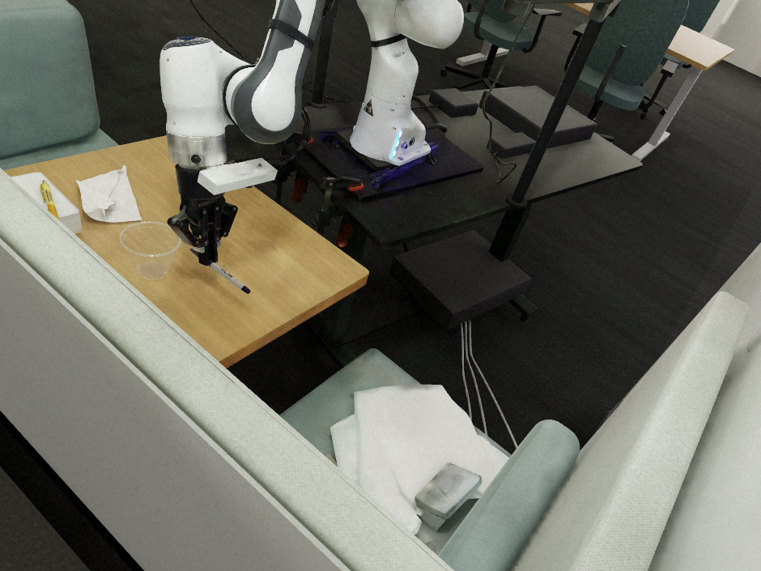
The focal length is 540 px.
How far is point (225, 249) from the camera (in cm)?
111.4
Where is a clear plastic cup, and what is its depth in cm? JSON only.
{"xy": [142, 240], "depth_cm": 100.2}
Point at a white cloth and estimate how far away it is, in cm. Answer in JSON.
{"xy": [112, 195], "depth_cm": 112.7}
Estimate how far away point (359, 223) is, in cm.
122.8
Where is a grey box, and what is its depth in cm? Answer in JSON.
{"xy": [457, 482], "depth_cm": 112.2}
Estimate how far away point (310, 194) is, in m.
2.63
